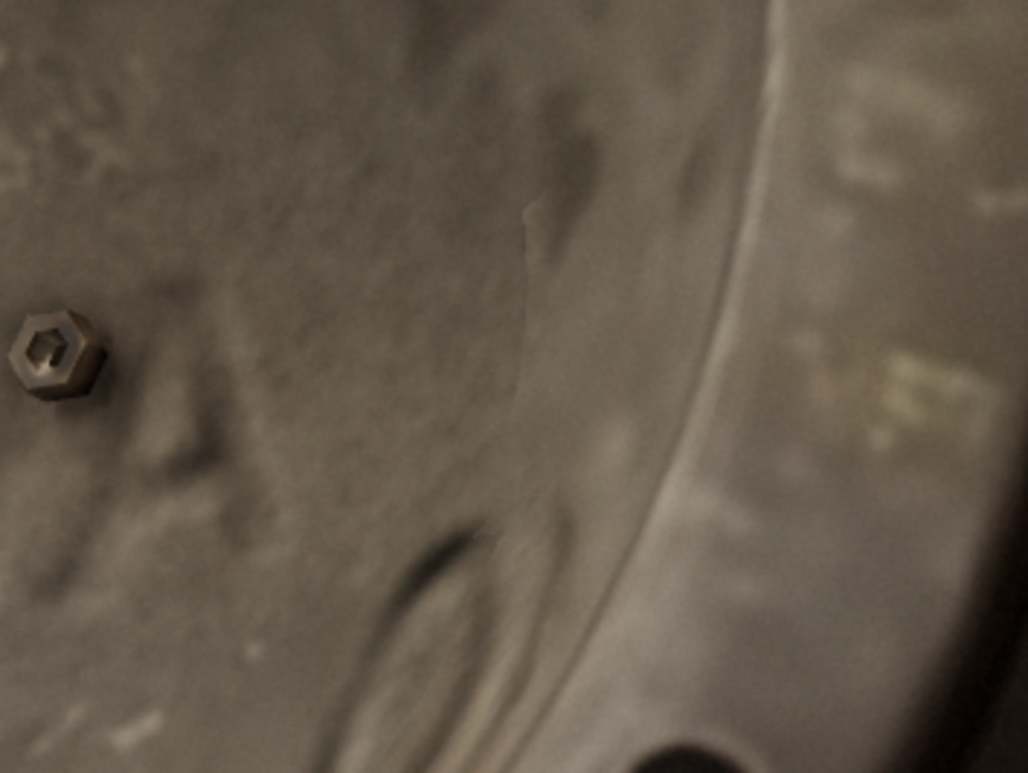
What's the small nut's width? 0.4 inches.
